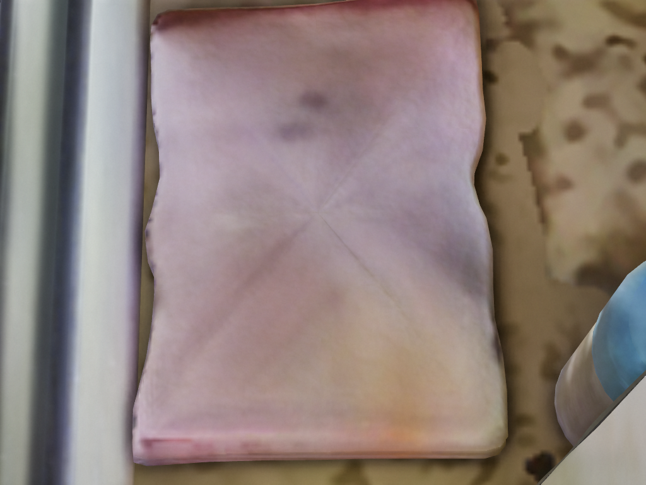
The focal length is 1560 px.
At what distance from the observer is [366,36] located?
1.225 ft

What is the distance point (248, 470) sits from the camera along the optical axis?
35.2 cm

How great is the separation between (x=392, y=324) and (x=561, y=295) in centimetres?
4.4

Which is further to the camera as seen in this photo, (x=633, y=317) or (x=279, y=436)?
(x=279, y=436)

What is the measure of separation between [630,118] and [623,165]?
13 millimetres

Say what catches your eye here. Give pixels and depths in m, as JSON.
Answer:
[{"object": "pink dish cloth", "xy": [342, 347], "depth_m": 0.349}]

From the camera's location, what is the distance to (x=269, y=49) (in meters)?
0.373

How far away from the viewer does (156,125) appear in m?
0.367

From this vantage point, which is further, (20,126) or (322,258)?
(20,126)

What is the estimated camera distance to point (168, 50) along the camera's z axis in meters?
0.372

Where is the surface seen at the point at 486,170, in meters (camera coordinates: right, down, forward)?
(0.039, -0.017, 0.376)

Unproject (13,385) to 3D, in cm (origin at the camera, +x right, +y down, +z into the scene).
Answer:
(-7.1, 3.3, 36.0)

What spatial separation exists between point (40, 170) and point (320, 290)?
77 mm

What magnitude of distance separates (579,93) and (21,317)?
5.72 inches

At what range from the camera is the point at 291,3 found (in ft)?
1.275

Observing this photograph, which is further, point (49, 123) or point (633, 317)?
point (49, 123)

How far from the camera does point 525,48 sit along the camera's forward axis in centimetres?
38.6

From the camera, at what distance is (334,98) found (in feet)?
1.206
